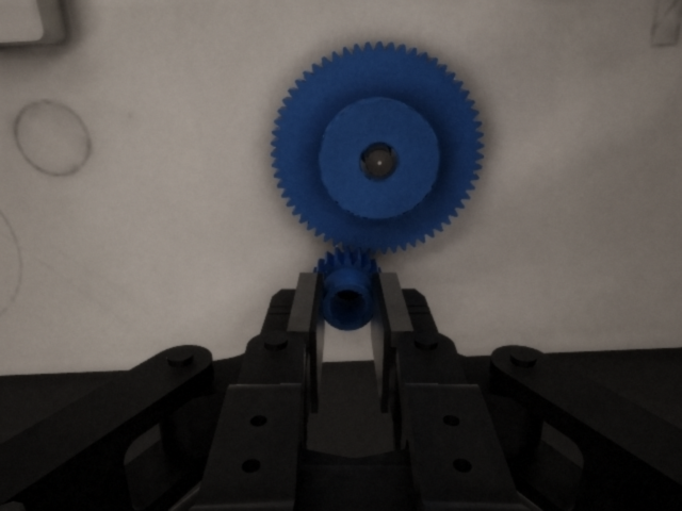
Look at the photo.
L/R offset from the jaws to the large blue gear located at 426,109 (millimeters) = 22 to the right
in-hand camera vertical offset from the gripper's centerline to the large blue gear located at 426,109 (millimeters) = 54 up
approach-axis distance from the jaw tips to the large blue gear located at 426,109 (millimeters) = 22
